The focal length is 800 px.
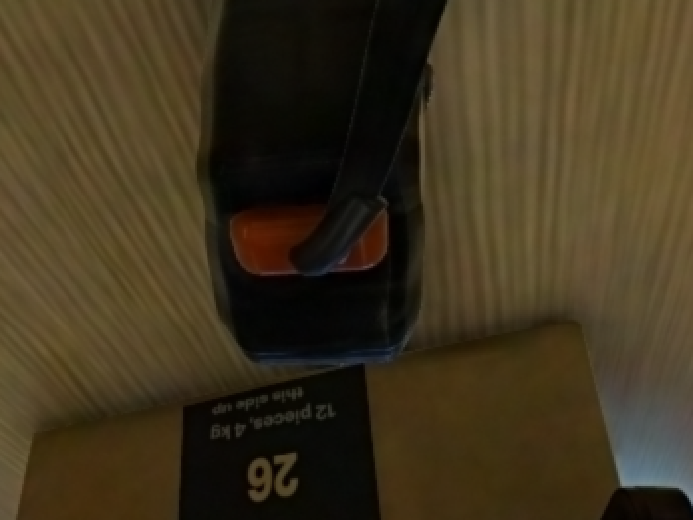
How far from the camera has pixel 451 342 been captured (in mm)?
265

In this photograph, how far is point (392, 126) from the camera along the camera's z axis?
9.2 cm

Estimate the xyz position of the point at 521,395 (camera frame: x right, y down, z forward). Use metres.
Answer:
(0.052, 0.041, 0.241)

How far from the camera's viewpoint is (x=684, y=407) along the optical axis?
0.310 meters

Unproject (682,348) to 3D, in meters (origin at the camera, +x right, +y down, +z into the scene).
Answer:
(0.111, 0.030, 0.275)

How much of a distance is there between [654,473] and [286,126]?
1.031ft

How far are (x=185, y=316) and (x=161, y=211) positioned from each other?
0.161 ft

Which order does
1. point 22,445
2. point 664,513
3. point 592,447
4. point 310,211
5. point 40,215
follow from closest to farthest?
point 664,513, point 310,211, point 40,215, point 592,447, point 22,445

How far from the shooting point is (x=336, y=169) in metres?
0.102

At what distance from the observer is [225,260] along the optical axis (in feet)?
0.384

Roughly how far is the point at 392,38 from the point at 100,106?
0.365ft

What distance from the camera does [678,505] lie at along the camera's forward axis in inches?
3.40

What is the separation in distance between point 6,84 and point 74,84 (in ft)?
0.048

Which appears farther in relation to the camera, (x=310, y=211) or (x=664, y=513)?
(x=310, y=211)

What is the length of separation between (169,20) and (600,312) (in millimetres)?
161

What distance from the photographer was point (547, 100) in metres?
0.186

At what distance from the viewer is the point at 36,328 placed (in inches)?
9.67

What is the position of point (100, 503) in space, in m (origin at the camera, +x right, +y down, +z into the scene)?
(-0.086, 0.085, 0.268)

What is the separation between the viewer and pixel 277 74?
110 millimetres

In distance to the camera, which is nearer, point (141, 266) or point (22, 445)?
point (141, 266)

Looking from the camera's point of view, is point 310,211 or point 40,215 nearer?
point 310,211

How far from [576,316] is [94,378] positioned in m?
0.163

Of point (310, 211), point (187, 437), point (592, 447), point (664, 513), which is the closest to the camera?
point (664, 513)
